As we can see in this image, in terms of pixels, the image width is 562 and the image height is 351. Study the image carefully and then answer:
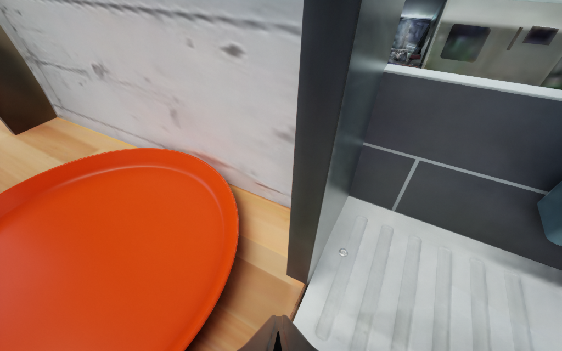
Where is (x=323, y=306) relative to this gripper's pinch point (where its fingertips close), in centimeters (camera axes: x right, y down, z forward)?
(2.5, 2.0, 4.8)

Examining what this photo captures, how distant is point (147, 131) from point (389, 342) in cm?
23.4

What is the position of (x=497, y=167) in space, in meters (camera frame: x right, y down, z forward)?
(0.115, -0.004, 0.127)

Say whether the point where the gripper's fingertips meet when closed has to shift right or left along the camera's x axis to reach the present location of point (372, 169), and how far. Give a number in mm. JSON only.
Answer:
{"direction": "right", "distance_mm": 65}

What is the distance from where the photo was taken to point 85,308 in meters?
0.129

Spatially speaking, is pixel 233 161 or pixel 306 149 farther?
pixel 233 161

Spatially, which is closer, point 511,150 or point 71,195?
point 511,150

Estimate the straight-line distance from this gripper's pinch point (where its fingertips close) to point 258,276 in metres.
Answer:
0.061

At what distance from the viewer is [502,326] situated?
4.96 inches

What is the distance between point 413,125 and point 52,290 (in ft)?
0.735

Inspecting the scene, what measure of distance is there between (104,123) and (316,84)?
0.262 meters

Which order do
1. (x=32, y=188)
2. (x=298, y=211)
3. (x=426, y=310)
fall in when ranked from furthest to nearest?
(x=32, y=188), (x=426, y=310), (x=298, y=211)

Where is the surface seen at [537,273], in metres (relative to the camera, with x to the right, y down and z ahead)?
(0.156, 0.060, 0.145)

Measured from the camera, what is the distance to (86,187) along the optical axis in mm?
193

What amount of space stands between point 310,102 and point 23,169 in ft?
0.937

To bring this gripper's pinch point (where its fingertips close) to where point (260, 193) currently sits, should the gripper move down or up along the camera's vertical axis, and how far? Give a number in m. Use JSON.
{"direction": "up", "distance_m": 0.040}

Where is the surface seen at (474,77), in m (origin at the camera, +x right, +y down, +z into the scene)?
(0.092, -0.047, 0.114)

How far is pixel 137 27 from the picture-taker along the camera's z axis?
0.145 metres

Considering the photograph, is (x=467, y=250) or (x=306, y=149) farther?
(x=467, y=250)

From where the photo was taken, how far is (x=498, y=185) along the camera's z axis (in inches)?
5.21

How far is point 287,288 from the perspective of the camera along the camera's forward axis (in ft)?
0.458

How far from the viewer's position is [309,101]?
0.232 feet

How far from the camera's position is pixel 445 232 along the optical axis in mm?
167

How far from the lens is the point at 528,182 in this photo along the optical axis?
124 mm

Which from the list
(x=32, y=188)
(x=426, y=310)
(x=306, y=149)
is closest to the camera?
(x=306, y=149)

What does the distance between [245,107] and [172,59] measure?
0.056 meters

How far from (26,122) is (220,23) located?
0.947 ft
